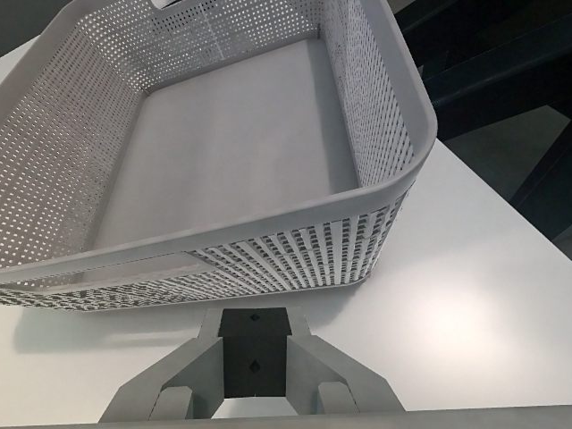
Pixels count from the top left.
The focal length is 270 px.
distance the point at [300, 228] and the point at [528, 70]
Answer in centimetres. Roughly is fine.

About 61 centimetres.

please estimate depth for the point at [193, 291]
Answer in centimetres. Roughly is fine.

About 17 centimetres.

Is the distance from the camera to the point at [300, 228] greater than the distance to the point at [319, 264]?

No.

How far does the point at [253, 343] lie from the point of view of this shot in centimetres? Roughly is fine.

About 7 centimetres.

